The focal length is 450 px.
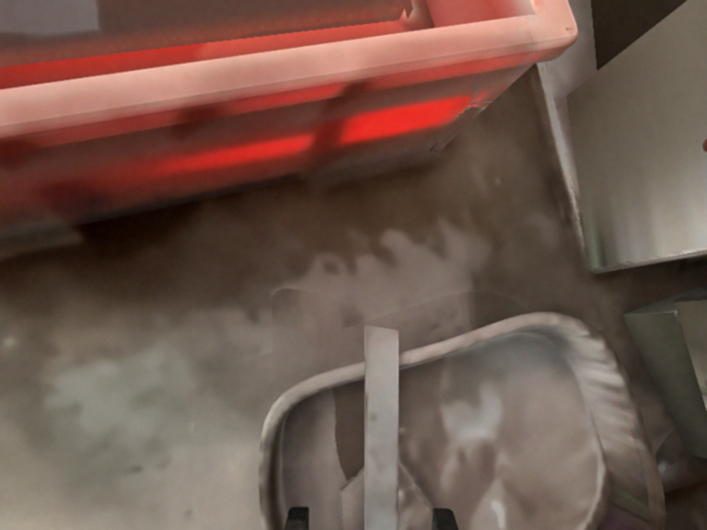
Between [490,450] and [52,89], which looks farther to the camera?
[490,450]

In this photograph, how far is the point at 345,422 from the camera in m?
0.24

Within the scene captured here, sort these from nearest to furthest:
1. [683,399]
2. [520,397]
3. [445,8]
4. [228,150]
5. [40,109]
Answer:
[40,109] → [228,150] → [445,8] → [520,397] → [683,399]

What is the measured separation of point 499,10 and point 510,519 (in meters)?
0.26

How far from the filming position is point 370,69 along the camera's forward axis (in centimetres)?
16.0

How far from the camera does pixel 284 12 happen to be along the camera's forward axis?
23.4 centimetres

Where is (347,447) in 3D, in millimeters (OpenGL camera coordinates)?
(-3, -98, -241)

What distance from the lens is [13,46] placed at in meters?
0.20

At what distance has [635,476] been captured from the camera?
25.4 centimetres

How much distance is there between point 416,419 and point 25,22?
10.82 inches

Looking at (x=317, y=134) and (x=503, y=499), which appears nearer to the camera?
(x=317, y=134)

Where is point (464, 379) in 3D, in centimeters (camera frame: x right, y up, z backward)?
(6.4, -6.6, -26.0)

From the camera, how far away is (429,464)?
0.815ft

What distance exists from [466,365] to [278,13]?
218 mm

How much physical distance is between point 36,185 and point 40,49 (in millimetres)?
71

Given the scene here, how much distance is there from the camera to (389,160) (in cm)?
29.6

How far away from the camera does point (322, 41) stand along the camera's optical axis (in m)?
0.24

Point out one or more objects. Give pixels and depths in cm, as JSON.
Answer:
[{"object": "flat grey strip", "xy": [384, 512], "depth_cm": 21.2}]
